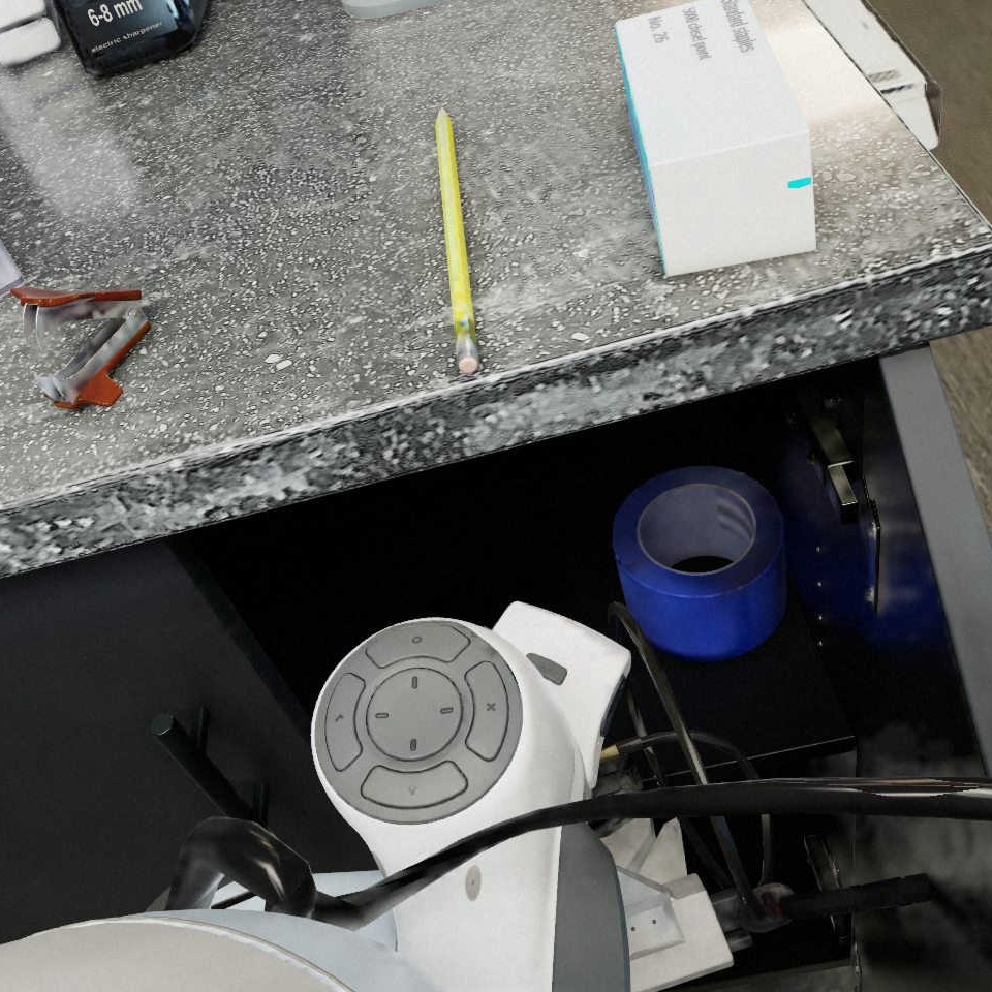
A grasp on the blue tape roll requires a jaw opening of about 10 cm.
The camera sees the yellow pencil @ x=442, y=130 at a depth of 49 cm.
